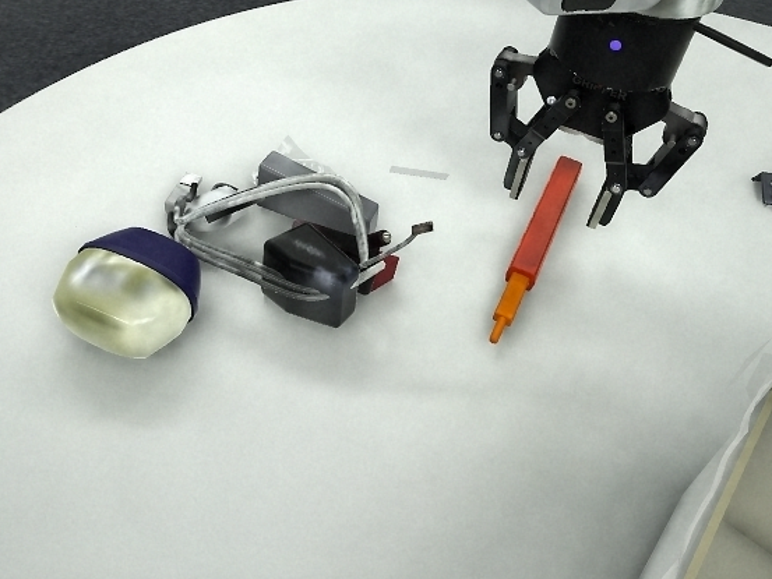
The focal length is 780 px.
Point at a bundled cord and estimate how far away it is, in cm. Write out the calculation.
Position in the image: (295, 278)
Edges: (262, 291), (320, 173)
Span in pixels = sqrt((320 - 262)**2 + (291 - 173)**2) = 131 px
Actual span ~ 8.2 cm
Distance = focal length * actual span / span in pixels = 780 * 8.2 / 131 = 48.8 cm
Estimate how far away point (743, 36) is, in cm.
82.8
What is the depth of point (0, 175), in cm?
54.0
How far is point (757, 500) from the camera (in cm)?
39.2
